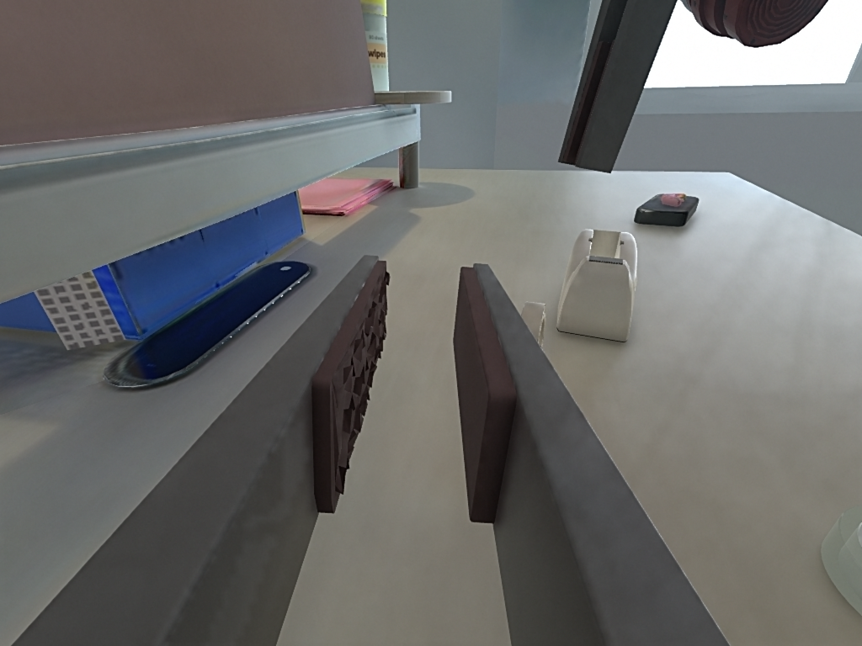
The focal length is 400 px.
Query: How far is the fingertip position from the dark blue elongated slab at (224, 309)?
Result: The gap is 0.290 m.
Query: How should I move — left/right, up/down — so the gripper aims at the point at (99, 6)?
Result: That's 0.169 m left and 0.102 m up.
Query: The white tape dispenser at (597, 252): how far in front of the fingers, along the direction the hand points?
Result: About 0.263 m along the axis.
